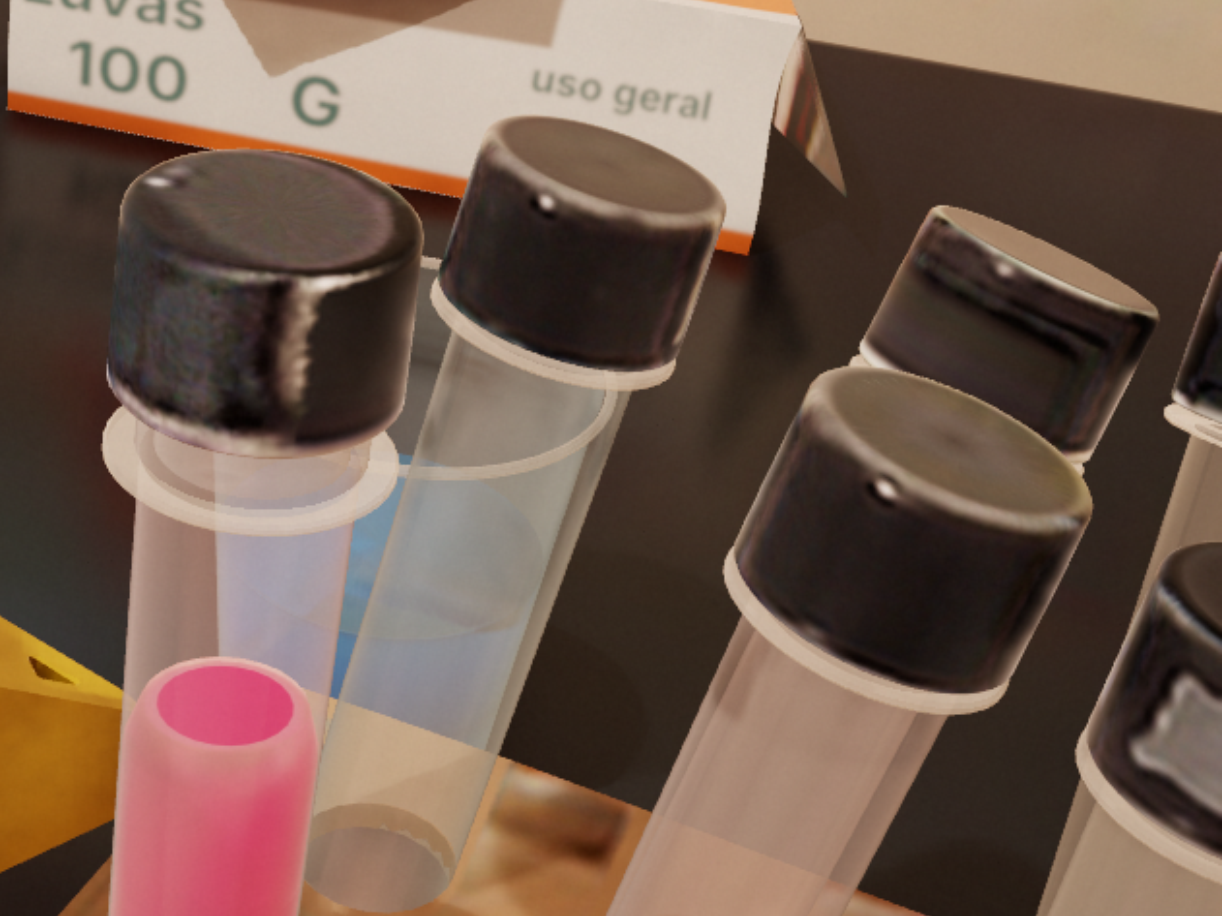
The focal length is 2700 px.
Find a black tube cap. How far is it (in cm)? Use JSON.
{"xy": [221, 334], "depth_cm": 25.9}
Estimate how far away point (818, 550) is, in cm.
25.9
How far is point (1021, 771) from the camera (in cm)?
51.9
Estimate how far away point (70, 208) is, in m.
0.650
